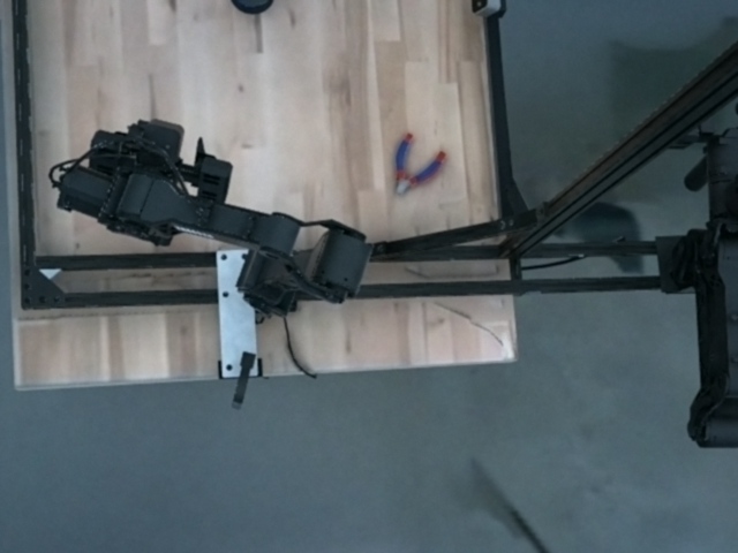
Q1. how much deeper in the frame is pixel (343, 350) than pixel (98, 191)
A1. Pixel (343, 350) is farther by 1.0 ft.

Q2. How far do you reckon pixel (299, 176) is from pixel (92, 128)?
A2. Approximately 1.0 ft.

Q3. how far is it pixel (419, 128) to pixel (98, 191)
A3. Just about 1.9 ft.

